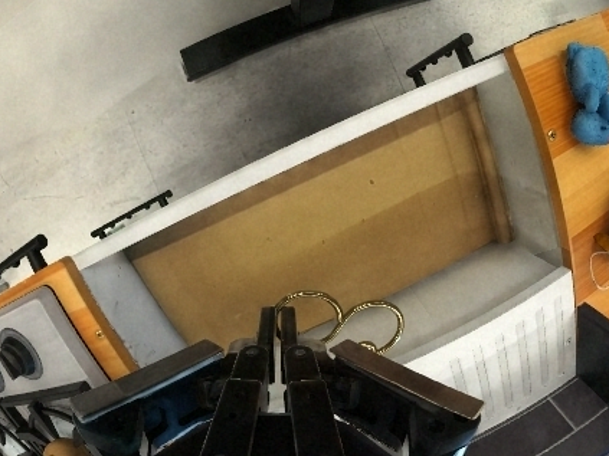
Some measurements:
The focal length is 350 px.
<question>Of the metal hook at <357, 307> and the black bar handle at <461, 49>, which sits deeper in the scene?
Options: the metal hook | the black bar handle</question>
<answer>the black bar handle</answer>
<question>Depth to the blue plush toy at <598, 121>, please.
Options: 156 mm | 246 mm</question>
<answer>156 mm</answer>
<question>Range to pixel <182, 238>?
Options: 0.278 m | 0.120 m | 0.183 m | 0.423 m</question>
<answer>0.278 m</answer>
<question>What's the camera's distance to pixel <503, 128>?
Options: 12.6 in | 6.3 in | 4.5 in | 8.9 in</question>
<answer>8.9 in</answer>
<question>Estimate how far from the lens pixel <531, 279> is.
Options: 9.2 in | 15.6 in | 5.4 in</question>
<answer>9.2 in</answer>
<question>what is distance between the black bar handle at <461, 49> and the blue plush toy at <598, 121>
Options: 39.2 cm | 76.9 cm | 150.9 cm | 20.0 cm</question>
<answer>20.0 cm</answer>
